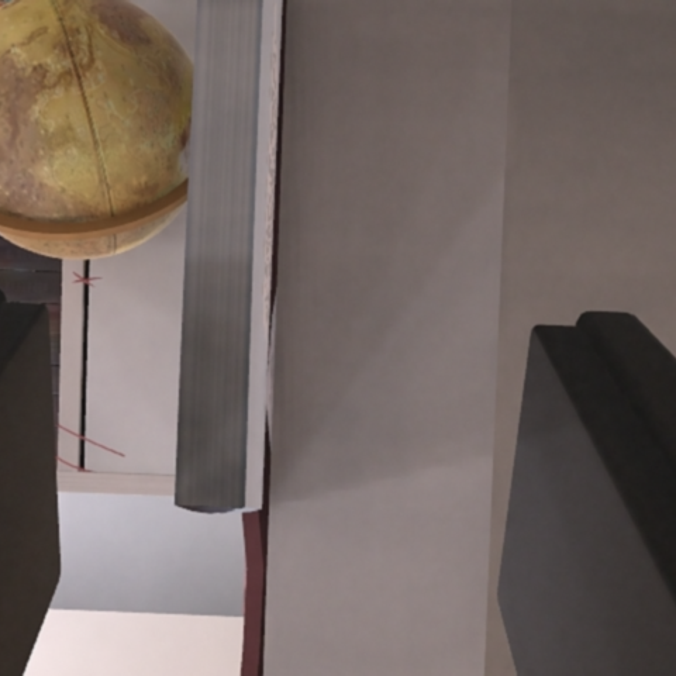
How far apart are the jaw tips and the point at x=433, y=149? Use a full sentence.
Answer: Distance from the claw tips to the point at x=433, y=149 is estimated at 69 mm.
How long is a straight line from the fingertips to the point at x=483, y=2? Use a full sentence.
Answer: Measured at the fingertips, my distance to the point at x=483, y=2 is 80 mm.
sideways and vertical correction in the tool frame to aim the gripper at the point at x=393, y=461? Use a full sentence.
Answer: To line the gripper up with the point at x=393, y=461 in its own frame, it should move 13 mm right and 28 mm down.
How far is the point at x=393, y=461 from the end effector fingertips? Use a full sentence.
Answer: Measured from the fingertips, the point at x=393, y=461 is 61 mm away.
